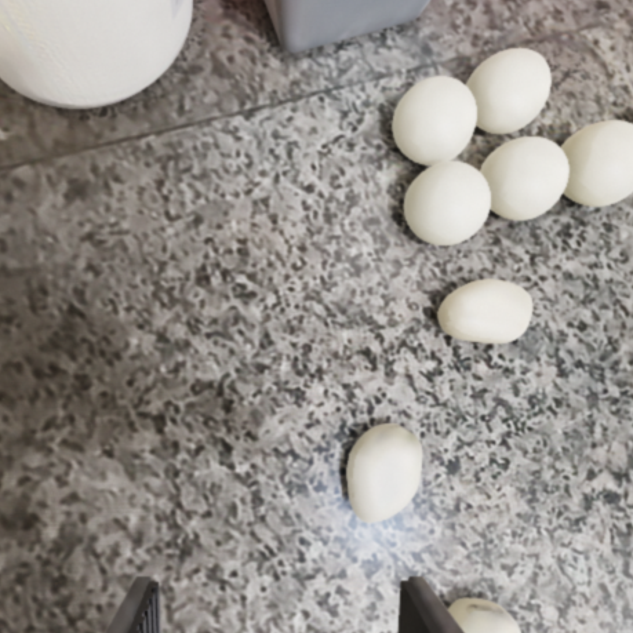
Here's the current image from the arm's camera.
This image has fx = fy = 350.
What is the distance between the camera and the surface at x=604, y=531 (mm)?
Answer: 249
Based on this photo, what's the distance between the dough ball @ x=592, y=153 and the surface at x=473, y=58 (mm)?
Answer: 114
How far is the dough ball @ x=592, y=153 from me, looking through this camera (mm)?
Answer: 277
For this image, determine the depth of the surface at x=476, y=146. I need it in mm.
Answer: 299
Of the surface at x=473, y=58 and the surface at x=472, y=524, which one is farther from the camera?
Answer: surface at x=473, y=58
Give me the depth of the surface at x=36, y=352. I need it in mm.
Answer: 196
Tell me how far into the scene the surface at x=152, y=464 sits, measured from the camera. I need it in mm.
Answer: 196
